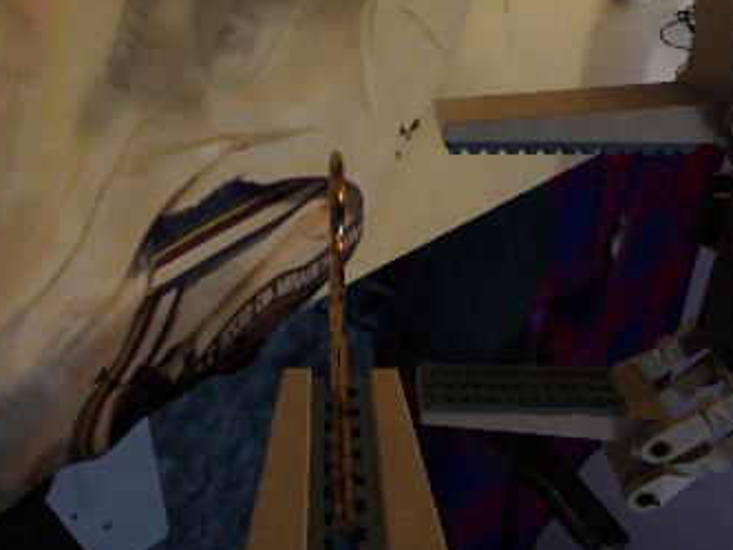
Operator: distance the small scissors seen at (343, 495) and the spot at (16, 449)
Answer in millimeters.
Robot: About 233 mm.
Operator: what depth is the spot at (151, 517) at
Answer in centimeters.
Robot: About 99.4 cm from the camera.
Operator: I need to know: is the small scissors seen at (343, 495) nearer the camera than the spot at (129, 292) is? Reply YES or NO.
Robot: YES.
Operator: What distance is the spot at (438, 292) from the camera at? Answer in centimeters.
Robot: It's 111.5 cm away.
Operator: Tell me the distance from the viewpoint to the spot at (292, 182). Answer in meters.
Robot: Depth: 0.335 m.
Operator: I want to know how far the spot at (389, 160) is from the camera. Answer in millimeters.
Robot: Close to 387 mm.
